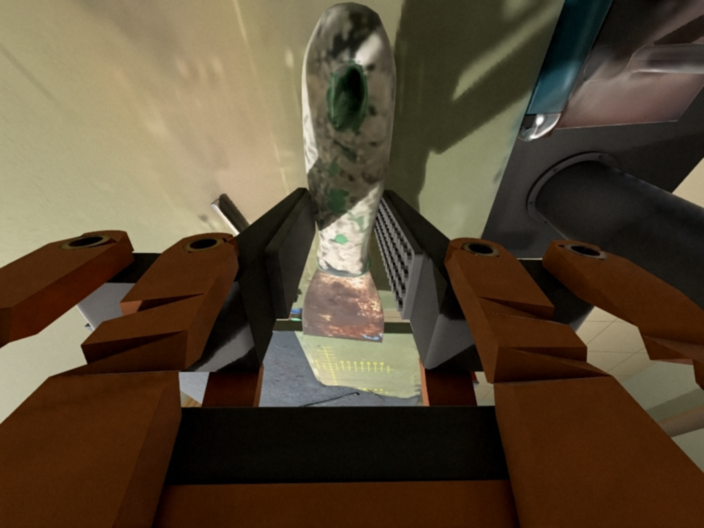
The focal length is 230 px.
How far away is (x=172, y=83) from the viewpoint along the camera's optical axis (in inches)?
5.08

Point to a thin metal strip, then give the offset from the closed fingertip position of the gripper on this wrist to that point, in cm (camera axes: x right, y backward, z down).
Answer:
(232, 224), offset (-9.1, -7.1, -0.7)

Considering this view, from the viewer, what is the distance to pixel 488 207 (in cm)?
16.3

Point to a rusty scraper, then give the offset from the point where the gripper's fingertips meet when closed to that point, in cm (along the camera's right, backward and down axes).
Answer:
(355, 178), offset (0.4, 2.5, -0.7)

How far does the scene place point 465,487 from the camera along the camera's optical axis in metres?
0.016

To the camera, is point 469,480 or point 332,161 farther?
point 332,161

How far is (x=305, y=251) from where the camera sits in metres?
0.084

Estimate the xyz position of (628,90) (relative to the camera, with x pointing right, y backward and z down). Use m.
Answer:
(0.153, -0.126, -0.096)

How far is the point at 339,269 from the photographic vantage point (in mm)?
123

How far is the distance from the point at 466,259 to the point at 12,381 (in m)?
1.823

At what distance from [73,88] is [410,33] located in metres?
0.194

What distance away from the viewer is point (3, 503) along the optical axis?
1.1cm

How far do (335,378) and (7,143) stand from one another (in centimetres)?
41.9

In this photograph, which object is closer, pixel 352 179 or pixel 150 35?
pixel 352 179

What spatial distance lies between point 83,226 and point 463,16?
0.320 meters

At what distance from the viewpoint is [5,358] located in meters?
0.960

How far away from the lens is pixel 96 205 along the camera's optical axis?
0.620 ft

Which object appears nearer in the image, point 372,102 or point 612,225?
point 372,102

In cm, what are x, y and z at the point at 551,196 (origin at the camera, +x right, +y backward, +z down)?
(48.2, -55.0, -16.2)
